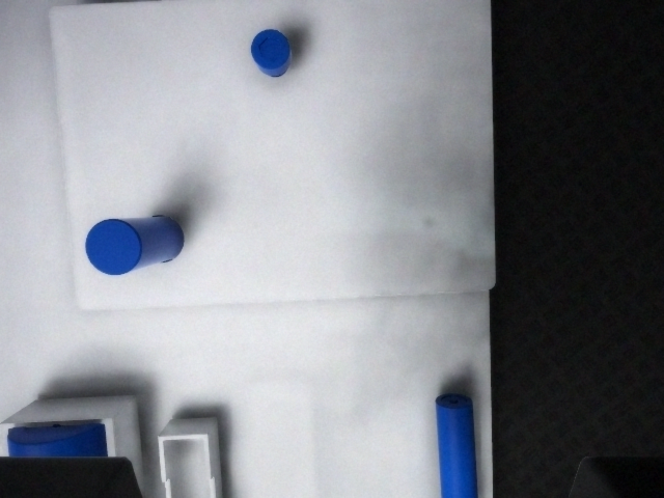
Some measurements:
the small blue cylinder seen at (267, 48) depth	14.5 centimeters
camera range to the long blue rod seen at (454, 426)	17.0 centimeters
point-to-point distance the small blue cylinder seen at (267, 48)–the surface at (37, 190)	10.5 centimeters
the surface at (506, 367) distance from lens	19.0 centimeters
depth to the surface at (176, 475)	18.0 centimeters
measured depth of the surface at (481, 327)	18.1 centimeters
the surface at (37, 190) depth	17.5 centimeters
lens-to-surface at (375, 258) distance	16.5 centimeters
